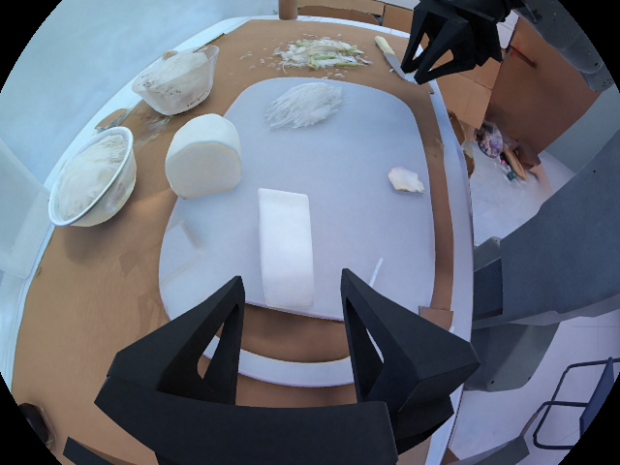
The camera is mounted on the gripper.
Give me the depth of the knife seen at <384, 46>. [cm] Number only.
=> 33.1
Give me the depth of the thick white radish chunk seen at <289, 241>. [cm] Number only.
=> 9.9
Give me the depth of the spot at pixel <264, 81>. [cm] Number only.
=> 25.4
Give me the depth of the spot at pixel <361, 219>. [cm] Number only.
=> 16.8
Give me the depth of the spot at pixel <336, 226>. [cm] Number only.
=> 16.5
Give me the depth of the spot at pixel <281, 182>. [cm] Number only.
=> 18.0
